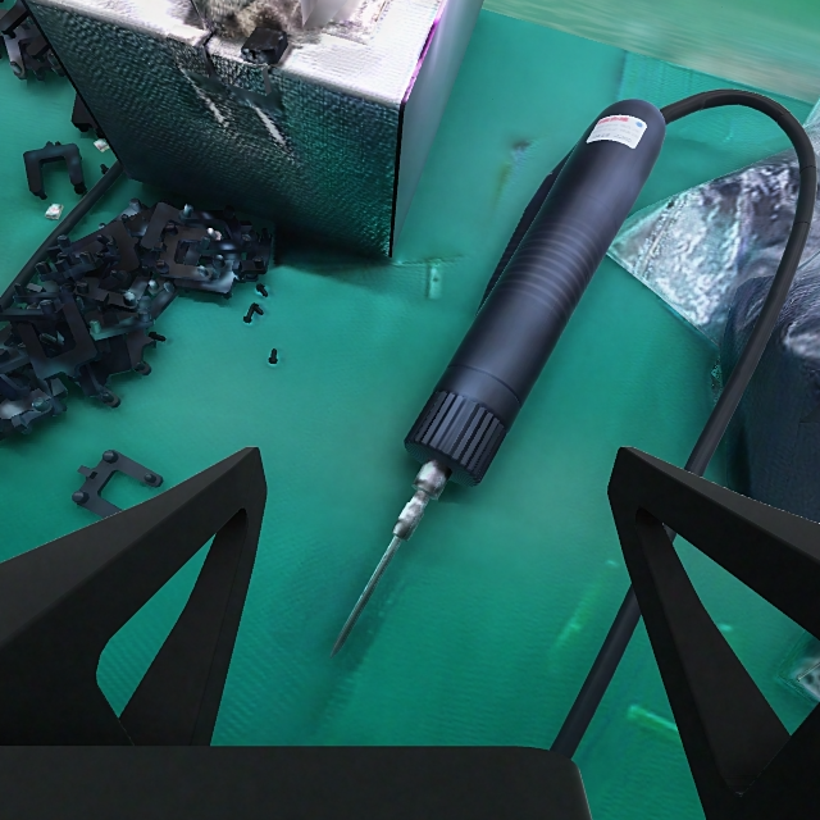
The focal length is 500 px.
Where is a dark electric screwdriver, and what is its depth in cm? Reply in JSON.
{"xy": [549, 242], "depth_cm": 19.8}
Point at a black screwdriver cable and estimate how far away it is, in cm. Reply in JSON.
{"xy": [757, 101], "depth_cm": 23.8}
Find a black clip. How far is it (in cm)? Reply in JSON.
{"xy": [26, 328], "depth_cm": 18.3}
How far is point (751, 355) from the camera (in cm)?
17.3
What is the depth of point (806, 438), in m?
0.179
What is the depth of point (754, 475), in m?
0.197
